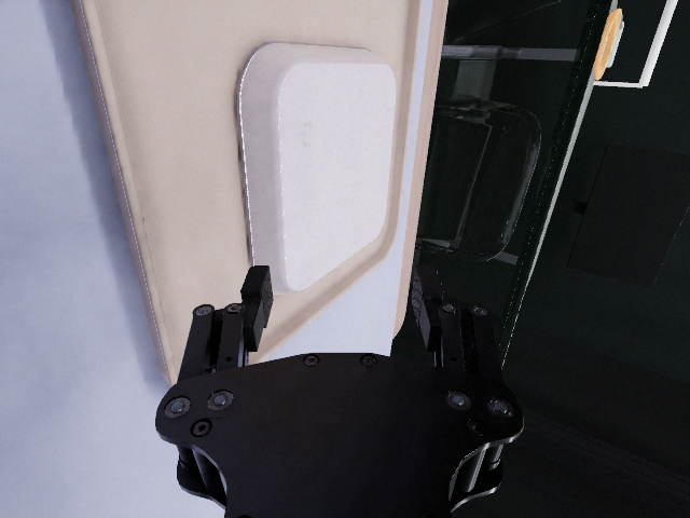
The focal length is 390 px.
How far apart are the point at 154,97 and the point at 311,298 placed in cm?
17.9

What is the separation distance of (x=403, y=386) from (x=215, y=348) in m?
0.072

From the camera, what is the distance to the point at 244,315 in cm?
13.3

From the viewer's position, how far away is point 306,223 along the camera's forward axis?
0.231m

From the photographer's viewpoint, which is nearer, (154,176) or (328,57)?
(154,176)

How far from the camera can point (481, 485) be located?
0.101 metres

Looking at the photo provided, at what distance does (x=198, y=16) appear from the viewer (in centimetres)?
16.0

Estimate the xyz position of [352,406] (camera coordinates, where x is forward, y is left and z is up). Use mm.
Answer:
(96, -2, -36)

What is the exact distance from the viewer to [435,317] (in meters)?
0.133

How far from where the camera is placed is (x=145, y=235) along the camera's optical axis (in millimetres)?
153

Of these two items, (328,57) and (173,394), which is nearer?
(173,394)

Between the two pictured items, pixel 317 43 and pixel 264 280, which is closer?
pixel 264 280

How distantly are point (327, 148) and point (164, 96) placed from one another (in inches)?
3.74

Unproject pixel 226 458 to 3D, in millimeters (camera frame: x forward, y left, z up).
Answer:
(84, 26, -43)

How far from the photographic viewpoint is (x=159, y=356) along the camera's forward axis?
0.617 ft

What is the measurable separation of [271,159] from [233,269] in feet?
0.215

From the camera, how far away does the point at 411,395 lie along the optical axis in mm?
98
